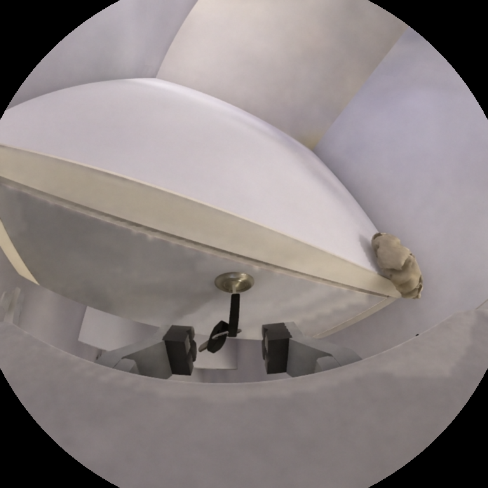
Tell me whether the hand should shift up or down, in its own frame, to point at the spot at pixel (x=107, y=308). Down.
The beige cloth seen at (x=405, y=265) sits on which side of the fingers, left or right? Right.
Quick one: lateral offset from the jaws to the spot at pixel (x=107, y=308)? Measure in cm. 13.8 centimeters left.
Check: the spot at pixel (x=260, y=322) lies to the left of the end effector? No.
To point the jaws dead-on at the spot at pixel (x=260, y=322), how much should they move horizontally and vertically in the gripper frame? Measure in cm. 3.1 centimeters right, 4.3 centimeters down.
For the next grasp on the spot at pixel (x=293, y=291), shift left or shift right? Right.
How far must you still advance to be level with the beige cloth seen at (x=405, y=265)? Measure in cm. 3.0 centimeters.
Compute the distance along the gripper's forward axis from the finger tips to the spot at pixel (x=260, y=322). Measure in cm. 10.5 centimeters.
